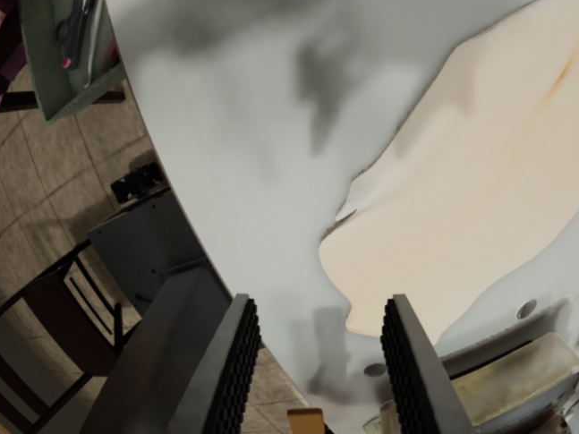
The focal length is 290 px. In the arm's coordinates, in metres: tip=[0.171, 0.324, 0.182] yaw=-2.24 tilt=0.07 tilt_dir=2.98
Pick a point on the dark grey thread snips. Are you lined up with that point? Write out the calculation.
Dark grey thread snips: at (75, 34)
Going straight down, the gripper lands at: (315, 205)
Offset right in the image ≈ -0.268 m
Offset up in the image ≈ 0.178 m
Image right, in the arm's axes = (cos(yaw), sin(yaw)) = (cos(-2.24), sin(-2.24)) = (-0.620, -0.784)
Image up, in the arm's axes = (-sin(yaw), cos(yaw)) = (0.784, -0.620)
Move = offset right × image right + offset up × image up = -0.268 × (-0.620, -0.784) + 0.178 × (0.784, -0.620) = (0.306, 0.100) m
Goal = tip + move = (0.171, 0.324) + (0.306, 0.100) = (0.477, 0.424) m
Distance to move = √(0.306² + 0.100²) = 0.322 m
Lined up (within 0.02 m)? 0.322 ≥ 0.02, so no
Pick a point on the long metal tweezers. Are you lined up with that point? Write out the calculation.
Long metal tweezers: at (91, 46)
Going straight down, the gripper lands at: (315, 205)
Offset right in the image ≈ -0.246 m
Offset up in the image ≈ 0.158 m
Image right, in the arm's axes = (cos(yaw), sin(yaw)) = (cos(-2.24), sin(-2.24)) = (-0.620, -0.784)
Image up, in the arm's axes = (-sin(yaw), cos(yaw)) = (0.784, -0.620)
Move = offset right × image right + offset up × image up = -0.246 × (-0.620, -0.784) + 0.158 × (0.784, -0.620) = (0.276, 0.095) m
Goal = tip + move = (0.171, 0.324) + (0.276, 0.095) = (0.447, 0.419) m
Distance to move = √(0.276² + 0.095²) = 0.292 m
Lined up (within 0.02 m)? 0.292 ≥ 0.02, so no
